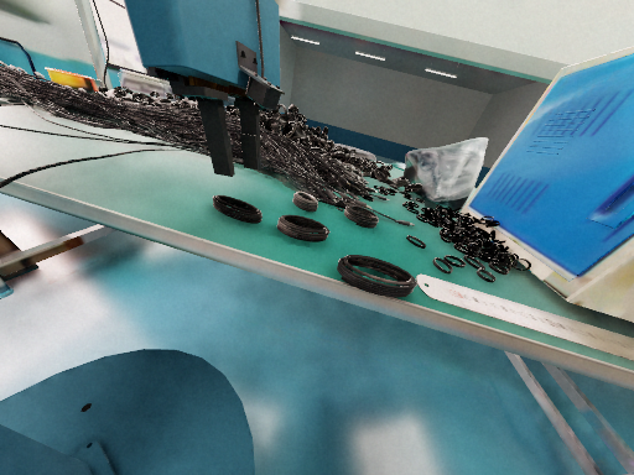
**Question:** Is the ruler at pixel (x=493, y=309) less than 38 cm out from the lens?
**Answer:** yes

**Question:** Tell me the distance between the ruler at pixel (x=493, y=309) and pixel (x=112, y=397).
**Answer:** 68 cm

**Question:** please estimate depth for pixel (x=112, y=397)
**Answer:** 38 cm

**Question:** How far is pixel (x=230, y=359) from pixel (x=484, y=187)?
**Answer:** 98 cm

